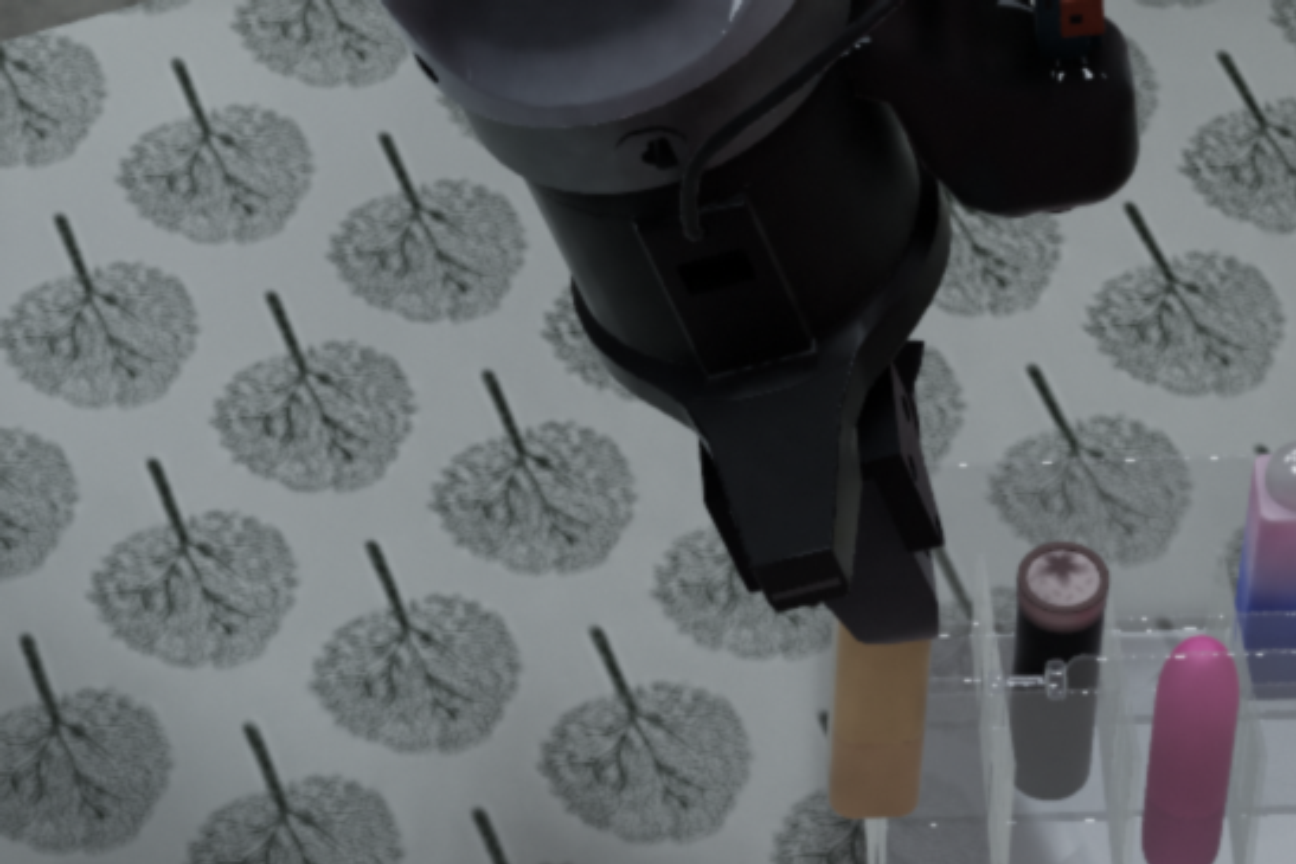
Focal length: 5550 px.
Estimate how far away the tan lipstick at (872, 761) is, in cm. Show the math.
Physical size ≈ 2.0 cm
Endpoints: (826, 759), (921, 764)
Apparent size = √((921 − 826)² + (764 − 759)²) = 95 px
Depth = focal length × physical size / apparent size = 5550 × 2.0 / 95 = 116.8 cm
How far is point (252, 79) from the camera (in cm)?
148.1
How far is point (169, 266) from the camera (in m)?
1.44
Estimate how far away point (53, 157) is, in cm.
146.2
